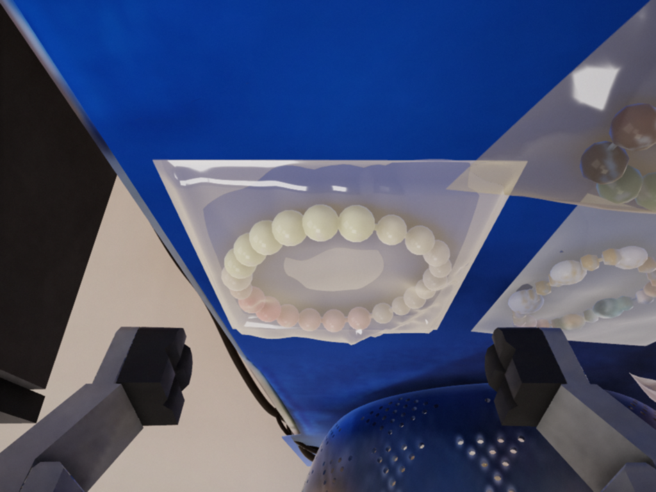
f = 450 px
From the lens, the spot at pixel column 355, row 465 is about 217 mm away.
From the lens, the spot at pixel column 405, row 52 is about 73 mm away.
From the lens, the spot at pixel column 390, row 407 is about 231 mm away.
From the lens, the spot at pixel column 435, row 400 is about 219 mm away.
